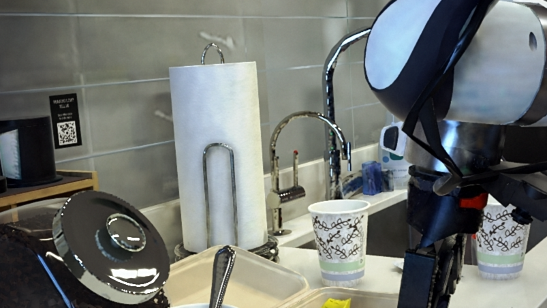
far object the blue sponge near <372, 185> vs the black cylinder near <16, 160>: the blue sponge
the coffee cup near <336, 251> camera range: 3.5 feet
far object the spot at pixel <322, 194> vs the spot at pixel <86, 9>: the spot at pixel <322, 194>
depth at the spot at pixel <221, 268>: 2.3 feet
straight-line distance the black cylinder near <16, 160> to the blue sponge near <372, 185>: 3.3 feet
